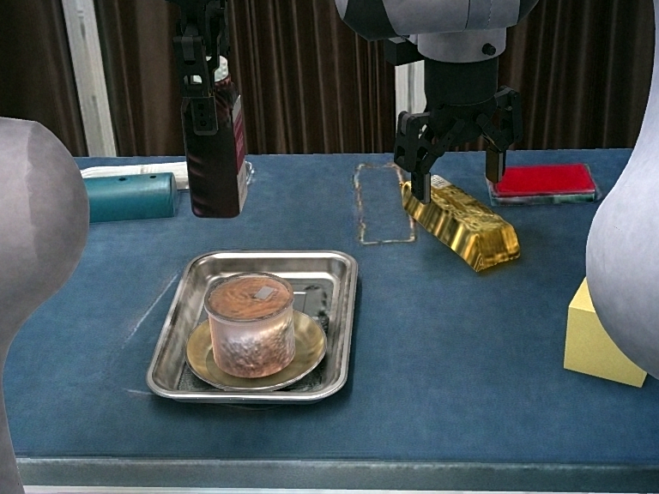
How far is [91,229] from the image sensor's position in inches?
48.40

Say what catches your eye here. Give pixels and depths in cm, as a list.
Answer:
- dark juice bottle [208,195]: 99.6 cm
- gold snack package [461,232]: 111.6 cm
- short cylindrical jar [255,343]: 93.6 cm
- teal holder [135,203]: 123.6 cm
- red box [579,189]: 122.5 cm

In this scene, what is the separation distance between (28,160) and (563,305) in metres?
0.66

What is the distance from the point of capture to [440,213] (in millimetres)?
1145

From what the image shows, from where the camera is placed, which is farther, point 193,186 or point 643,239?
point 193,186

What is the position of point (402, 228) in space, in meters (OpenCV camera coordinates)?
(0.084, -0.021, 1.196)

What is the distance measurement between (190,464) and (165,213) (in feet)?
1.42

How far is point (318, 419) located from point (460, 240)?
11.95 inches

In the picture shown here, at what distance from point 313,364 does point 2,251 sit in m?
0.49

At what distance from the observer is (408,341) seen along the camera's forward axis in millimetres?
1005

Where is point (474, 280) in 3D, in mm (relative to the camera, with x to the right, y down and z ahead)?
(151, 34, 1095)

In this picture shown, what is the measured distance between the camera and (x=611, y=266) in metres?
0.46

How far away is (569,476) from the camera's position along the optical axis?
86.0 cm

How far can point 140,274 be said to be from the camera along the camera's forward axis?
1.14 metres

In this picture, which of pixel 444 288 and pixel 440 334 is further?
pixel 444 288

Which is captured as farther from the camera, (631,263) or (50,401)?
(50,401)

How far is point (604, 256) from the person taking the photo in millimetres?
461

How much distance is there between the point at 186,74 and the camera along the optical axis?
0.90 metres
